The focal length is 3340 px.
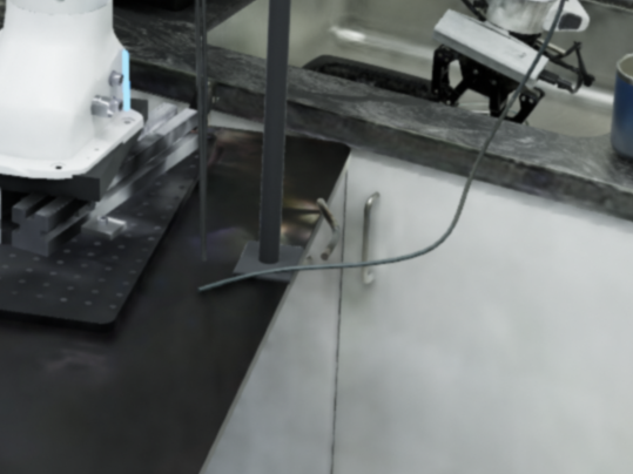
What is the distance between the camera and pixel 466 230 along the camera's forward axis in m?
3.714

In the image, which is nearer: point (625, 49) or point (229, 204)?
point (229, 204)

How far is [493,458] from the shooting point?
12.522 ft

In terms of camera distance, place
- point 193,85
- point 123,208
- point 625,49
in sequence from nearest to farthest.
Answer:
point 123,208 < point 193,85 < point 625,49

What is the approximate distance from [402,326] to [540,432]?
198 mm

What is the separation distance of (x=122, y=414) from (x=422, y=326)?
70.1 cm

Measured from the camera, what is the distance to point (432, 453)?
3.856 m

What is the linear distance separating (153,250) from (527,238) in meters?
0.466

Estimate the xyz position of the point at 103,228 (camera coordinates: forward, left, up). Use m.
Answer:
(3.462, 0.220, 0.009)

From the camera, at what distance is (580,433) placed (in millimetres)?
3746

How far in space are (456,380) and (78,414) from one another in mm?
745

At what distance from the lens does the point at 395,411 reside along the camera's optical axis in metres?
3.859

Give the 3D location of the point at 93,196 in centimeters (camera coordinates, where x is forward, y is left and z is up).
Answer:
(343.7, 22.9, 4.2)

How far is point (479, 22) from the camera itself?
3855mm

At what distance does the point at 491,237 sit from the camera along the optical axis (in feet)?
12.144

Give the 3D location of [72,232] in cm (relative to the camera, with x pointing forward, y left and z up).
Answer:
(345.1, 25.2, 0.4)

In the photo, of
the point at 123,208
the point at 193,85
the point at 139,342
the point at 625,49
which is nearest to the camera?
the point at 139,342

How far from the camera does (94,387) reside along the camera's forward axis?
3.208 metres

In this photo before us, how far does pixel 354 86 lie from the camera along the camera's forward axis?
3.791 meters

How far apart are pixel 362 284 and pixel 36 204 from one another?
1.705 feet

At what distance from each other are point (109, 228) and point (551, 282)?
526mm

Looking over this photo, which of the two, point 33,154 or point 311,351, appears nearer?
point 33,154

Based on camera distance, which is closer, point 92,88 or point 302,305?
point 92,88
